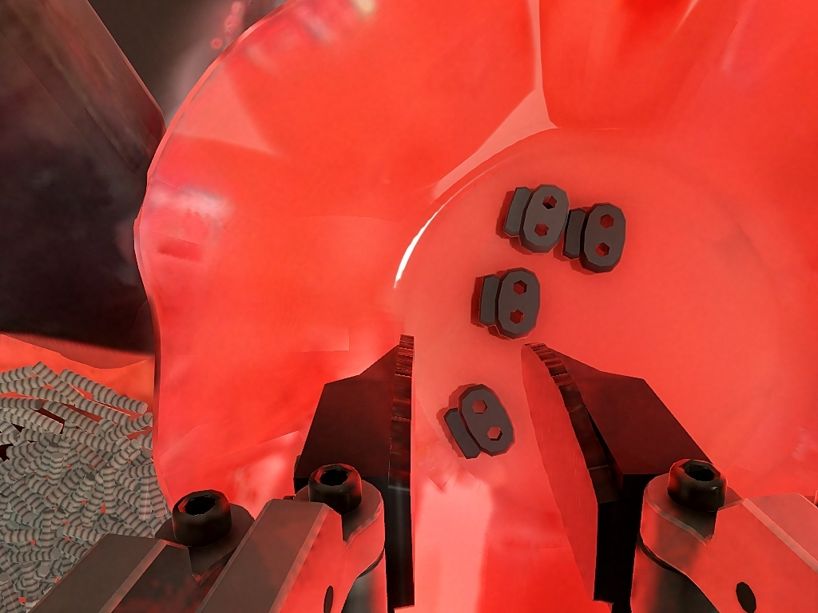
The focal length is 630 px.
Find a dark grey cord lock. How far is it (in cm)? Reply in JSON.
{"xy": [497, 292], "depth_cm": 19.3}
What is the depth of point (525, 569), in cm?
17.9
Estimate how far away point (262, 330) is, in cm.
16.3
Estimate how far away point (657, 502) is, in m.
0.07
